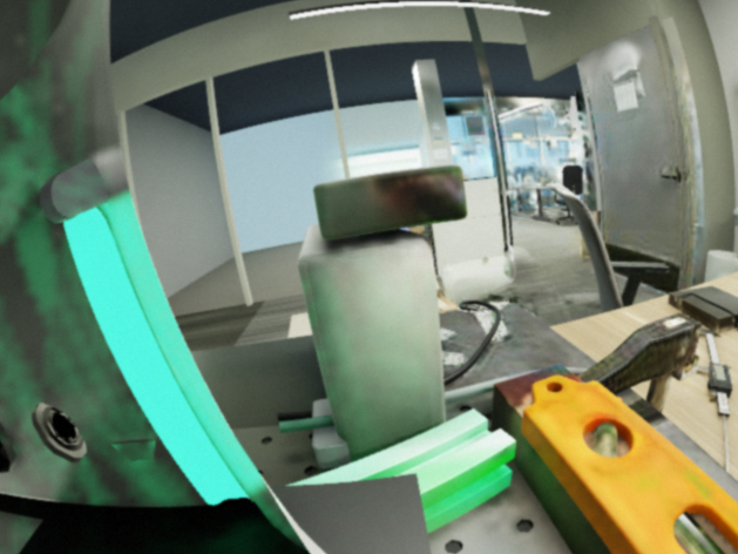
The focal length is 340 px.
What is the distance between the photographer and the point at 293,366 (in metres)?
0.260

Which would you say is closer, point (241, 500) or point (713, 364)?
point (241, 500)

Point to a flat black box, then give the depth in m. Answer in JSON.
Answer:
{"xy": [712, 304], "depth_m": 0.400}

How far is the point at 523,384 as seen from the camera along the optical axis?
0.428 feet

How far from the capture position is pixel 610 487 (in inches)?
2.55

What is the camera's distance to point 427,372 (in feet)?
0.404

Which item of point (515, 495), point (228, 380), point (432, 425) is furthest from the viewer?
point (228, 380)

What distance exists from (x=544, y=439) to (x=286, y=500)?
8.2 cm

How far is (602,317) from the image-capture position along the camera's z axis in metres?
0.512

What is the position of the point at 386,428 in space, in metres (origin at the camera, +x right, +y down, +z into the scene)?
(0.007, 0.060, 0.127)

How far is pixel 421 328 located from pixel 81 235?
0.104 m

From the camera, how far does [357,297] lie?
0.371 ft

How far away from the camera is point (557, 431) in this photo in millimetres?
93

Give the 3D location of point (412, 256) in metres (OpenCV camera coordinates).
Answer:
(0.014, -0.007, 0.112)

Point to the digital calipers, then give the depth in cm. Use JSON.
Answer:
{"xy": [720, 372], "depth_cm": 25.6}

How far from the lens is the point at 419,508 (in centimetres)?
6.7

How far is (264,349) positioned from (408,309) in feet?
0.733

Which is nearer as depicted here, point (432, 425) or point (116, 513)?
point (116, 513)

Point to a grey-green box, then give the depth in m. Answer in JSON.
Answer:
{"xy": [374, 365], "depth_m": 0.119}

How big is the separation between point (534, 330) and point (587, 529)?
0.203 metres
